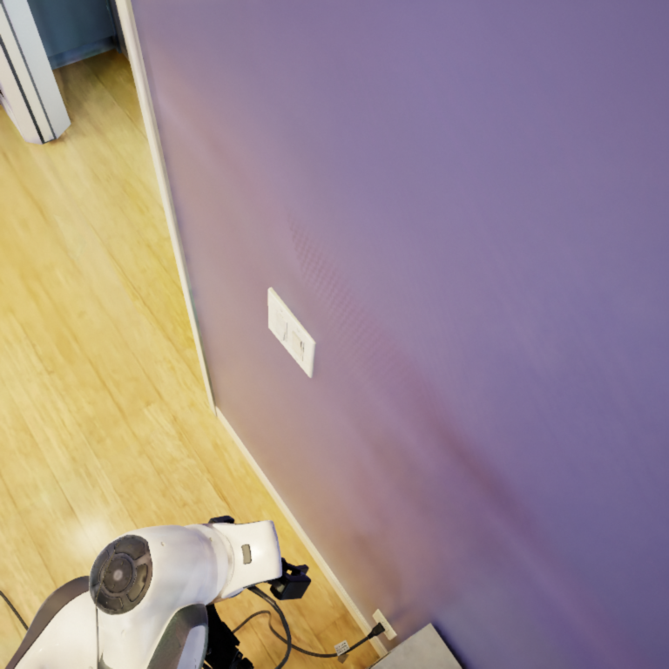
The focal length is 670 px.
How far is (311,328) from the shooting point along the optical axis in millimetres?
1022

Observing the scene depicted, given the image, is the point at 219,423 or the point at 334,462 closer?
the point at 334,462

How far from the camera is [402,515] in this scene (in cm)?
111.6

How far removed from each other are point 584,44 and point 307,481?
134.4 centimetres

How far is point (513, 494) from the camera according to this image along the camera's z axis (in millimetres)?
737

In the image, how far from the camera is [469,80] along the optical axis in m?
0.47

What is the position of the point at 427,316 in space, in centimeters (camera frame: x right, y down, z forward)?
(9.7, -1.9, 69.7)

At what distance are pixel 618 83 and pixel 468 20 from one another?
12.0 centimetres

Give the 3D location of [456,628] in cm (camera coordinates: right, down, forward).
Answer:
(21.7, 52.4, 118.7)

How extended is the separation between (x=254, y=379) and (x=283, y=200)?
0.73 m

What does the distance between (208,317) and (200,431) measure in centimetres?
74.9

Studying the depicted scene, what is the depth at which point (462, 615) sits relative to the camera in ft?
3.67

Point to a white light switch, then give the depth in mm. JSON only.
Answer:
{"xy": [308, 355], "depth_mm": 1086}

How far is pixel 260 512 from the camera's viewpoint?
6.946 feet

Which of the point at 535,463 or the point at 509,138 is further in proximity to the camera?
the point at 535,463

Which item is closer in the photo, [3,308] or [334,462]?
[334,462]

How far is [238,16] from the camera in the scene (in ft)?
2.33

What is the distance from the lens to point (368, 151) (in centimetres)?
63.1
